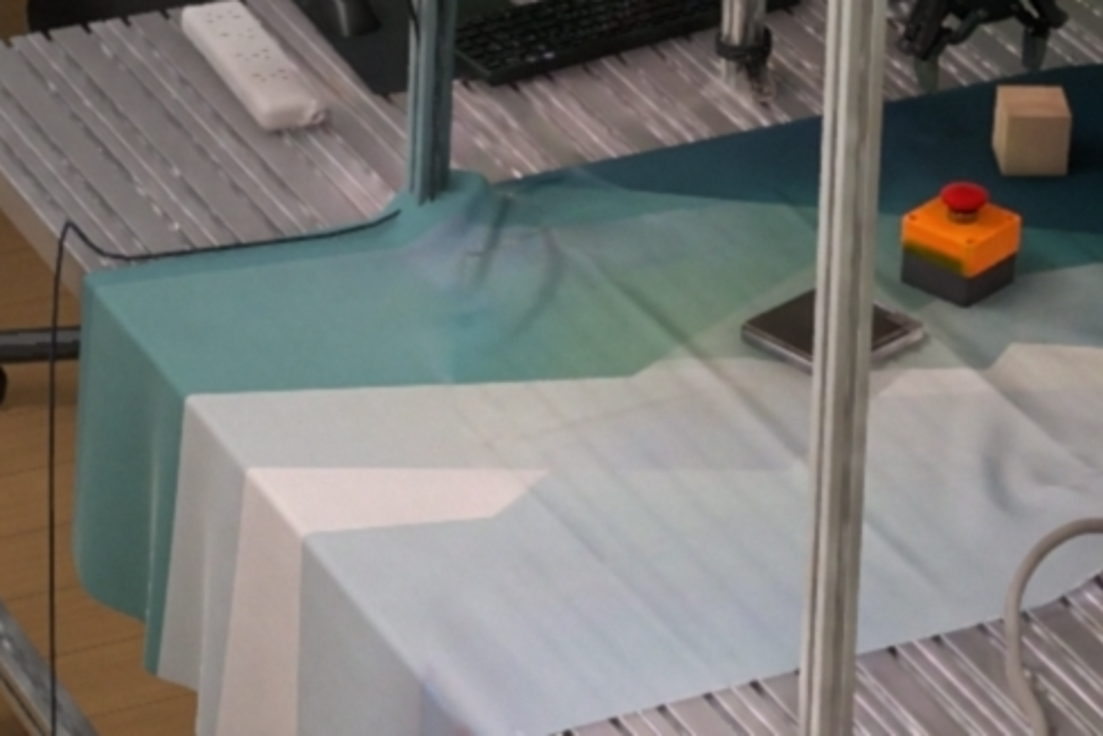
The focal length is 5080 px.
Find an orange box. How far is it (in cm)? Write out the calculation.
Location: (971, 244)
Endpoints: (957, 305), (963, 182)
Size in pixels = sqrt((963 - 957)**2 + (305 - 182)**2) = 123 px
Real size ~ 10.8 cm
Distance from the camera = focal length * real size / size in pixels = 5080 * 10.8 / 123 = 446.0 cm
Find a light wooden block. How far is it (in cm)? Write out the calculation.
Location: (1038, 136)
Endpoints: (1032, 87), (1032, 175)
Size in pixels = 175 - 87 = 88 px
Real size ~ 8.2 cm
Distance from the camera = focal length * real size / size in pixels = 5080 * 8.2 / 88 = 473.4 cm
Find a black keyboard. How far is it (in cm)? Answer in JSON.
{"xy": [485, 55], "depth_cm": 479.2}
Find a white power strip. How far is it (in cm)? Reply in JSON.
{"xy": [266, 100], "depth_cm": 466.5}
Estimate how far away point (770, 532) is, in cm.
407.9
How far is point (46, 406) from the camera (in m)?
5.70
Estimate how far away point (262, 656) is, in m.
4.18
